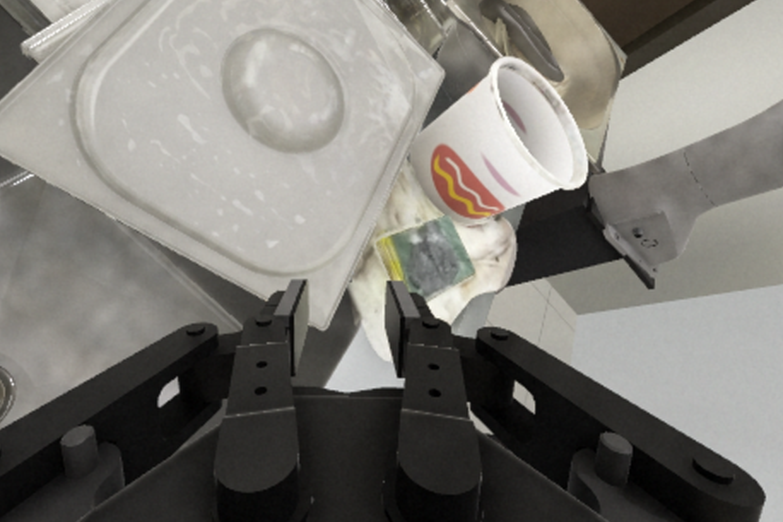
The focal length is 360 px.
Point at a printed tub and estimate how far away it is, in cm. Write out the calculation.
Location: (465, 178)
Endpoints: (453, 104), (540, 195)
Size in the image = √((540 − 453)² + (195 − 104)²) = 126 px
Physical size ≈ 13.0 cm
Depth = focal length × physical size ÷ size in the image = 360 × 13.0 ÷ 126 = 37.1 cm
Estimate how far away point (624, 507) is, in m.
0.06
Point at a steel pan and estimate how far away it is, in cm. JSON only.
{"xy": [590, 110], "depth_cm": 53.5}
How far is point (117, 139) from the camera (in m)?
0.24
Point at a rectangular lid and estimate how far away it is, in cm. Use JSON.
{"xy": [180, 139], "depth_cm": 26.5}
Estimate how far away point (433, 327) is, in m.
0.11
